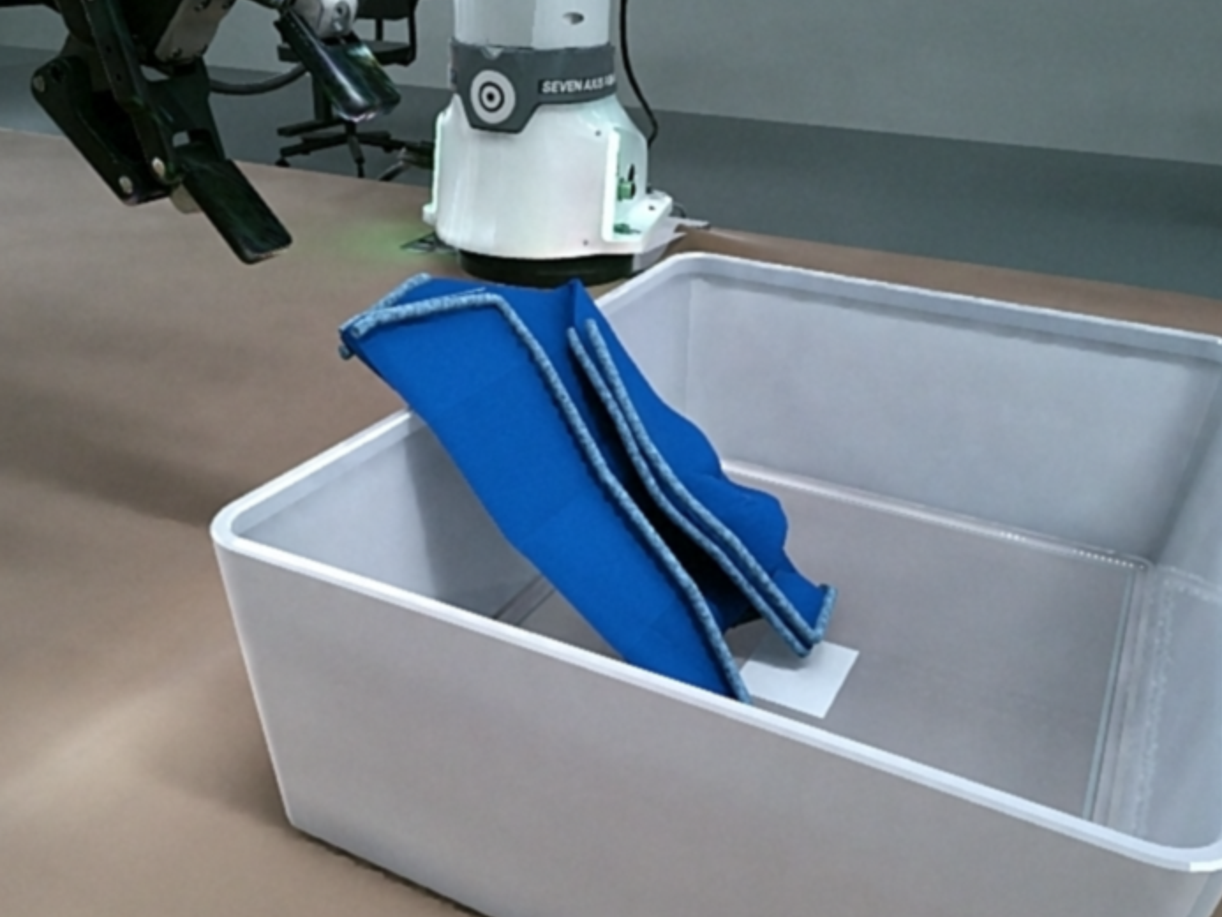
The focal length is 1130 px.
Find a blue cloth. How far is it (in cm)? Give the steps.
Pixel: (676, 584)
Opposite edges: (421, 275), (738, 626)
Span in pixels = sqrt((738 - 421)^2 + (626 - 275)^2) = 473 px
True span ≈ 17.0 cm
Depth = focal length * true span / span in pixels = 1130 * 17.0 / 473 = 40.6 cm
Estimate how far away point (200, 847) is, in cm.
33.0
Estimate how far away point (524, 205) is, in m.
0.803
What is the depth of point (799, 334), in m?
0.527
